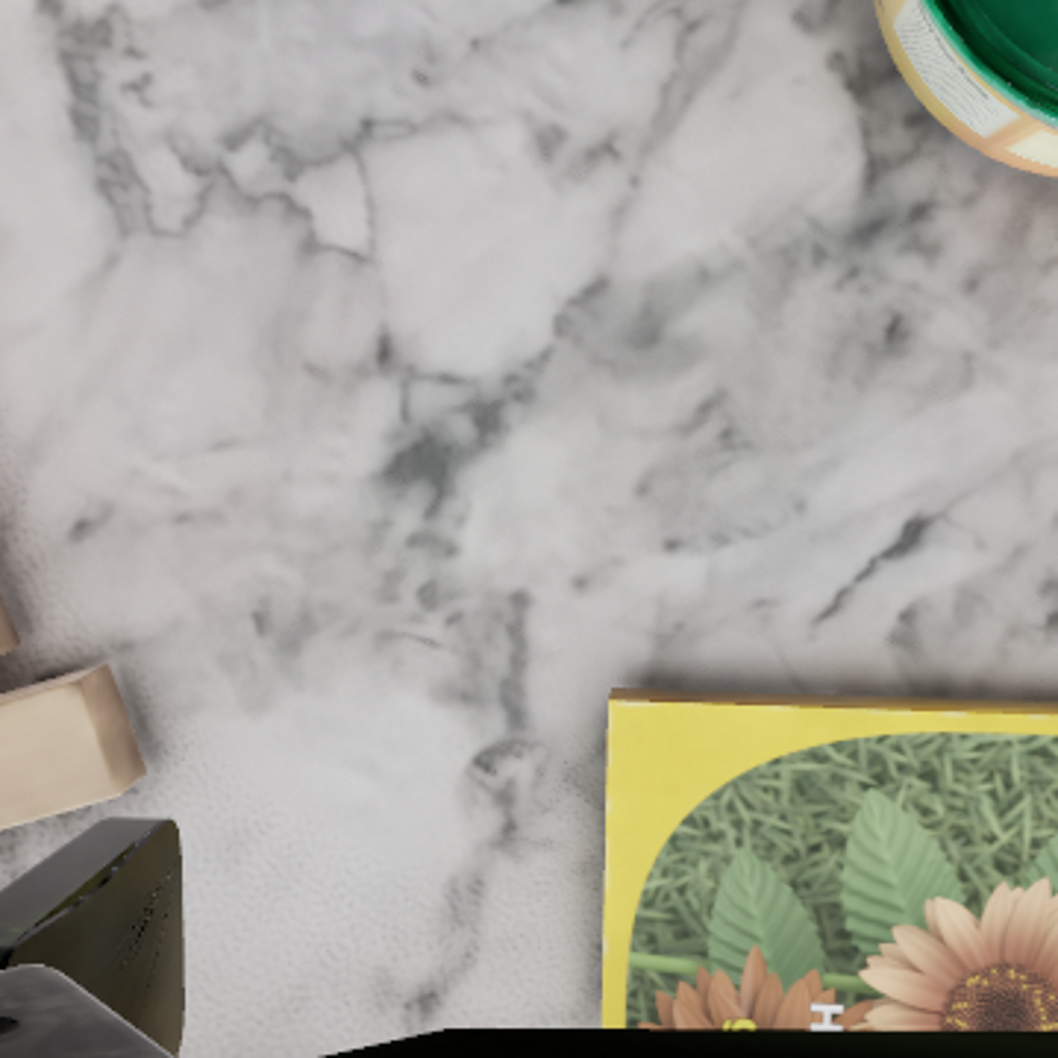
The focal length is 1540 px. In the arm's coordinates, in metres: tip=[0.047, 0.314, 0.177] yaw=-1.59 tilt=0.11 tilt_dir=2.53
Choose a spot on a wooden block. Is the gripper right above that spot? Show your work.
Wooden block: pixel (39, 730)
Where the gripper would land: (698, 577)
Gap right in the picture ≈ -0.129 m
Gap up in the picture ≈ -0.029 m
Picture right, in the arm's axes = (cos(yaw), sin(yaw)) = (cos(-1.59), sin(-1.59)) = (-0.019, -1.000)
Picture up, in the arm's axes = (-sin(yaw), cos(yaw)) = (1.000, -0.019)
Move = gap right * picture right + gap up * picture up = -0.129 * (-0.019, -1.000) + (-0.029) * (1.000, -0.019) = (-0.027, 0.130) m
Goal = tip + move = (0.047, 0.314) + (-0.027, 0.130) = (0.020, 0.444) m
Distance to move = sqrt((-0.027)^2 + 0.130^2) = 0.133 m
Lined up (within 0.02 m)? 0.133 >= 0.02, so no
